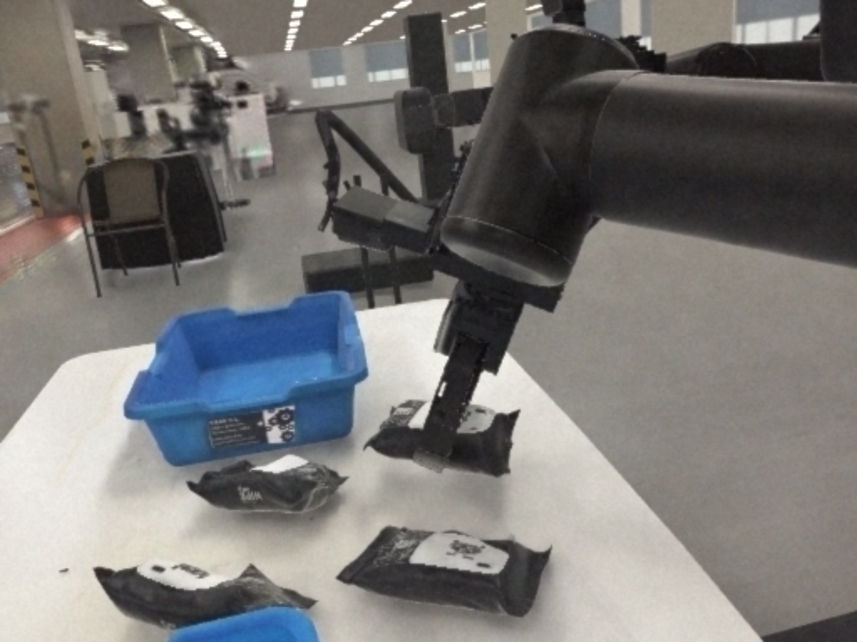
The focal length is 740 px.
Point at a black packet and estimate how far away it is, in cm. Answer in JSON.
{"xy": [298, 485], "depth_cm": 58.8}
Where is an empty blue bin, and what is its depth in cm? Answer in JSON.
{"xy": [189, 408], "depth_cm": 68.9}
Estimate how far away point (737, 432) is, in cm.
219.3
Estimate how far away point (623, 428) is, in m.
2.285
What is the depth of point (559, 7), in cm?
71.0
